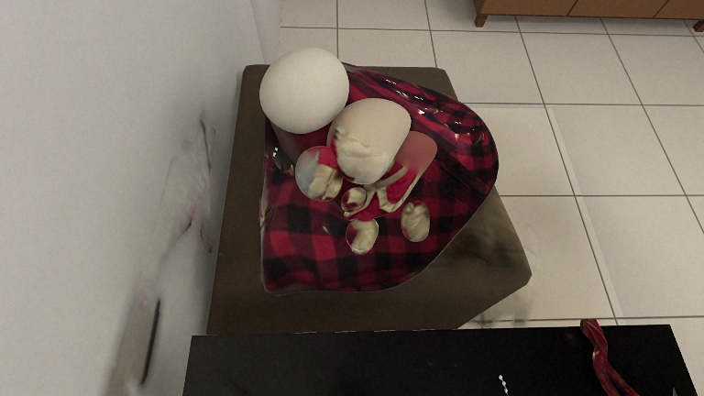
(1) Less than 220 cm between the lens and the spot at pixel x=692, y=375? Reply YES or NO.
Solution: YES
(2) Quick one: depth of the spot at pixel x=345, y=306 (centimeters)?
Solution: 67.7
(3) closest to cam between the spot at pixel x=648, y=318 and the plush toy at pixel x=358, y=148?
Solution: plush toy at pixel x=358, y=148
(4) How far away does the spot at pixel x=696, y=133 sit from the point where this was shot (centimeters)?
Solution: 160.4
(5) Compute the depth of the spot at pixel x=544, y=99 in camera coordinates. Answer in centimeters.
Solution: 165.1
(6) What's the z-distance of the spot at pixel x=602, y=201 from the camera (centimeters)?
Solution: 143.0
